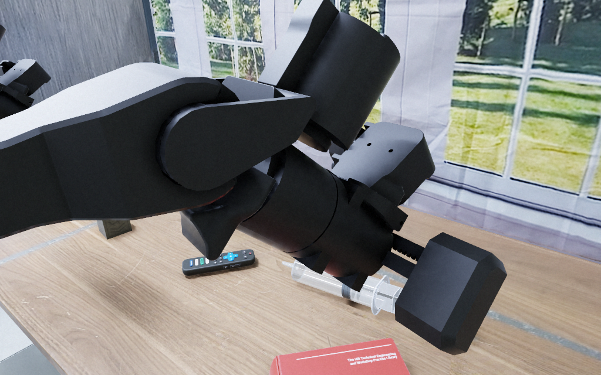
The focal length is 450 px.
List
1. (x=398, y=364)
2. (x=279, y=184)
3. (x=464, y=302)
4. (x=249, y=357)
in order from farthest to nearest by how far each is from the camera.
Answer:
(x=249, y=357)
(x=398, y=364)
(x=464, y=302)
(x=279, y=184)

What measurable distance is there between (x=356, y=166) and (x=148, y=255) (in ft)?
2.335

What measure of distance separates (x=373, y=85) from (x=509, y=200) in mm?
741

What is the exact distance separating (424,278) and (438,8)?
709 mm

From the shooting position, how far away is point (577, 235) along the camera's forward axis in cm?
82.1

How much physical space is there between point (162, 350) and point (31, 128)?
57.4cm

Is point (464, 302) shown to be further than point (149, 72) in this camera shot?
Yes

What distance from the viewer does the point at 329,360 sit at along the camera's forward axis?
0.582 meters

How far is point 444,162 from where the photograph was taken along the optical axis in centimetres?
94.0

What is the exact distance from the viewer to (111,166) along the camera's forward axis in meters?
0.169

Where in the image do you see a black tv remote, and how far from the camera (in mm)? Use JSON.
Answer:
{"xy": [188, 268], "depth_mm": 822}

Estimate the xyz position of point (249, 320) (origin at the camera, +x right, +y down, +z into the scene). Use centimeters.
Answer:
(-8.1, 21.2, 71.3)

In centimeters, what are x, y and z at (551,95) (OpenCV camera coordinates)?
(42.8, -15.7, 76.4)

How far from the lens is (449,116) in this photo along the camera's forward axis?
35.20 inches

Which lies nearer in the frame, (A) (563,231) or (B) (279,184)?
(B) (279,184)

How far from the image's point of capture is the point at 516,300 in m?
0.727

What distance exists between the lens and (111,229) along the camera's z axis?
3.175ft

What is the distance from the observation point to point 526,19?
75.2 centimetres
